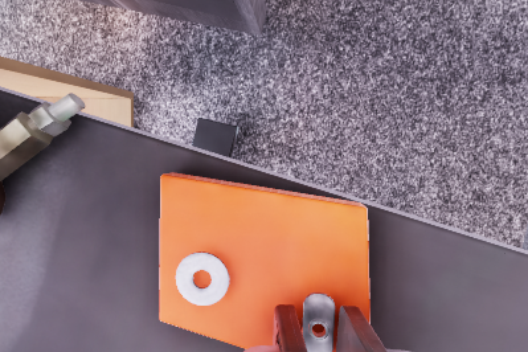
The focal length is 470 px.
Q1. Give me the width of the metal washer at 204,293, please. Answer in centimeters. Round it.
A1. ~2 centimeters

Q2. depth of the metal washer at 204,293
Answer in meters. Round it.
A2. ~0.17 meters

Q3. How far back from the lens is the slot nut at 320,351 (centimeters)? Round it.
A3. ~17 centimeters

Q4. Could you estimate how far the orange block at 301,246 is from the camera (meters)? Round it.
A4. ~0.17 meters

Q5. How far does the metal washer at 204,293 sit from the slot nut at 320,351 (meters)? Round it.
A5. ~0.05 meters

